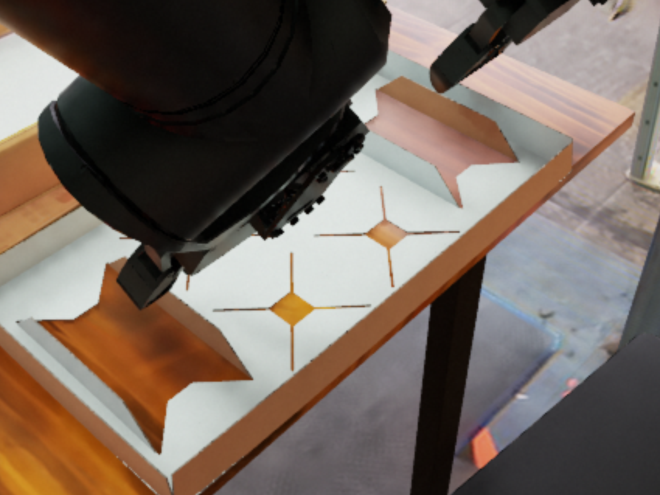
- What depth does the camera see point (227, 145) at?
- Approximately 326 mm
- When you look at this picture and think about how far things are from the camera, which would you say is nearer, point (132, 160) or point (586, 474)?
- Point (132, 160)
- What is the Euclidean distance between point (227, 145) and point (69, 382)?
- Approximately 372 mm
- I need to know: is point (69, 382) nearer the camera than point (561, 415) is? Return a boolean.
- True
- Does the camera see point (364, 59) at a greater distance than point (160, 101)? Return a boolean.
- True
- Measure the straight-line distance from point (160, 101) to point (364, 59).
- Approximately 82 mm
